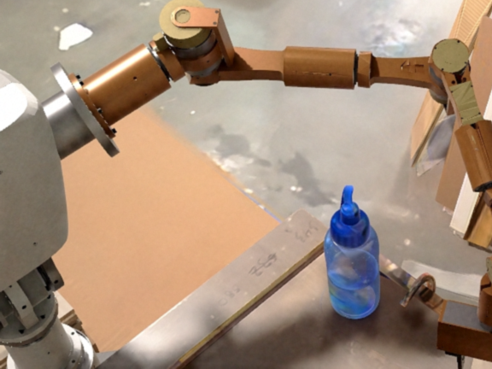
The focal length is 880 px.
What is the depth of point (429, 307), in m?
1.61
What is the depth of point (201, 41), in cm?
133.3
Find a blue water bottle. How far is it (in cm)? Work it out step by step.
Pixel: (360, 289)
Edge pixels: (327, 274), (379, 270)
Apparent size = sqrt((379 - 327)**2 + (274 - 270)**2) = 52 px
Actual size ~ 9.1 cm
Depth = focal length * actual size / apparent size = 880 * 9.1 / 52 = 154.0 cm
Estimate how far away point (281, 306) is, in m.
1.63
